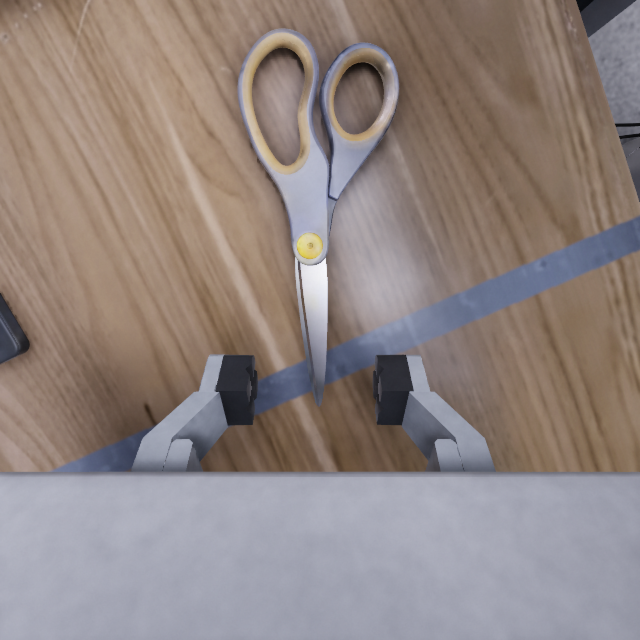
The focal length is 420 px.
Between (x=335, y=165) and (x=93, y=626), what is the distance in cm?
20.2

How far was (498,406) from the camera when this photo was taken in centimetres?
25.1

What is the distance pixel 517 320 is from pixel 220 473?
20.4 centimetres

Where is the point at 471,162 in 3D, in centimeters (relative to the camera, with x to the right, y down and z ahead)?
(8.3, -8.6, 22.8)

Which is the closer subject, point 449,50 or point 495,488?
point 495,488

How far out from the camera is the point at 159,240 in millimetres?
233

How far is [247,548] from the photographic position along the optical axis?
3.28 inches

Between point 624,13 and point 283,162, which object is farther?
point 624,13

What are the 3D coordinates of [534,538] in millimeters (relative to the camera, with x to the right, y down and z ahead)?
(44, 44, 85)

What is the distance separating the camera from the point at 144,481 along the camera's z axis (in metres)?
0.094

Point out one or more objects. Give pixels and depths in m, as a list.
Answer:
- scissors (301, 180): 0.217 m

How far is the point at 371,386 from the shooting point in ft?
0.815

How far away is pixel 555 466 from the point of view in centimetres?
25.8

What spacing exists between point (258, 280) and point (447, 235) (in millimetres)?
110

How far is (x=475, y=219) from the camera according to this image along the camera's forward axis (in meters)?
0.233

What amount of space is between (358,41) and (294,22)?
0.113 feet

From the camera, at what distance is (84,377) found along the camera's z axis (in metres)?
0.246

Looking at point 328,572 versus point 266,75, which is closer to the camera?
point 328,572
